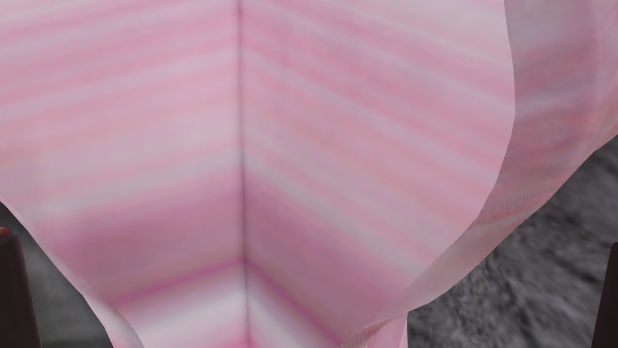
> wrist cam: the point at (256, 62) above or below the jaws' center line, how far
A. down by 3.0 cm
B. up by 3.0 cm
B
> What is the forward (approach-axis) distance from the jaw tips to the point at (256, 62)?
1.4 cm
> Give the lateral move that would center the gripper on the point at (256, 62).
Left by 0.8 cm
